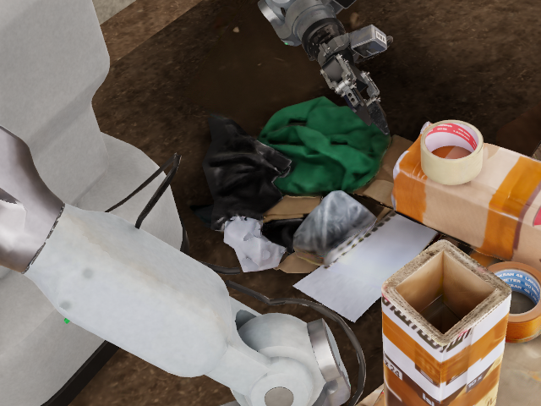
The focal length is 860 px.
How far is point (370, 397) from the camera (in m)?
1.392
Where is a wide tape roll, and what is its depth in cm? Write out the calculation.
Pixel: (456, 176)
Edges: (451, 120), (451, 185)
Apparent size = 185 - 120 = 65 px
True size ~ 9.9 cm
Distance from the camera = focal length * true size / apparent size = 860 * 9.9 / 65 = 131.0 cm
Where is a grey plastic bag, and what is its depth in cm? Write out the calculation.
Pixel: (344, 225)
Edges: (303, 258), (359, 202)
Apparent size = sqrt((359 - 303)**2 + (258 - 202)**2) = 79 px
True size ~ 15.6 cm
Distance from the camera = focal length * true size / apparent size = 860 * 15.6 / 79 = 169.8 cm
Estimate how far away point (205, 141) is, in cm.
198.0
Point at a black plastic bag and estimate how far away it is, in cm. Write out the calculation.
Pixel: (253, 190)
Edges: (204, 173), (274, 180)
Apparent size = sqrt((274 - 204)**2 + (180 - 173)**2) = 70 px
True size ~ 15.6 cm
Distance from the camera = focal length * true size / apparent size = 860 * 15.6 / 70 = 191.7 cm
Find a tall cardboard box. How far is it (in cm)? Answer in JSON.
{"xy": [442, 329], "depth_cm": 104.7}
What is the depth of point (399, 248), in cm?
163.9
